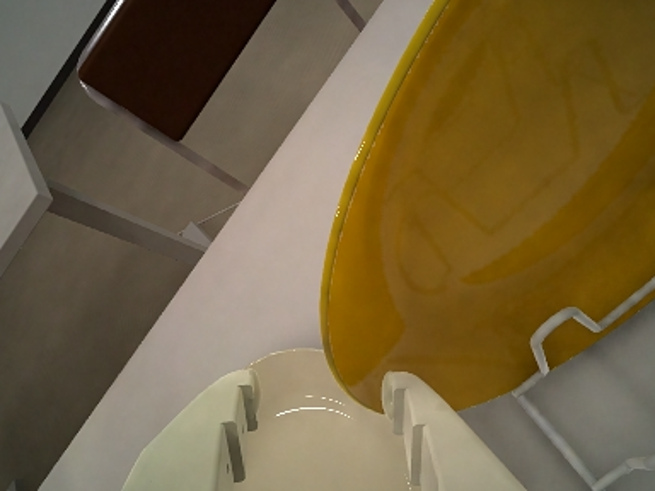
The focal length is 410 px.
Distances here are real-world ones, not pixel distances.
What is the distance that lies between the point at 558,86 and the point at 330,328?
95 mm

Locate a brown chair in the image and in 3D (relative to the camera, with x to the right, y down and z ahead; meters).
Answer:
[144, 58], at (-0.277, -0.283, 0.638)

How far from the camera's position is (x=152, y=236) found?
1.26 m

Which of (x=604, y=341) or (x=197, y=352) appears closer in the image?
(x=604, y=341)

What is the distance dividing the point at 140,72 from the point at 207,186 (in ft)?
3.81

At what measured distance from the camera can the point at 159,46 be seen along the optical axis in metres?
0.64

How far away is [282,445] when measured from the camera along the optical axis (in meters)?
0.28

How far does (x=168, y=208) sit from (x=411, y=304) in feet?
6.27

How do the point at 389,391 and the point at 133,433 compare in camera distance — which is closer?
the point at 389,391

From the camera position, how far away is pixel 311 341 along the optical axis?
30.2 centimetres

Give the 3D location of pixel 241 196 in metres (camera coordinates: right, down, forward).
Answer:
(-0.333, -0.188, 1.619)

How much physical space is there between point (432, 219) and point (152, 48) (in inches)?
25.88

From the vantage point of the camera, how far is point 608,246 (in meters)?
0.18

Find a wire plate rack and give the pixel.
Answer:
(599, 485)

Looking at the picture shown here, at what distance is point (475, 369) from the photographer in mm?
169

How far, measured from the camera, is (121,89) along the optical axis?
640 millimetres

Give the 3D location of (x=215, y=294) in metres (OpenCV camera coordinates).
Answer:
(-0.101, 0.044, 0.381)

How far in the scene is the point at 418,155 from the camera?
11.0 cm

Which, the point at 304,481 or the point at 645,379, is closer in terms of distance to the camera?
the point at 645,379
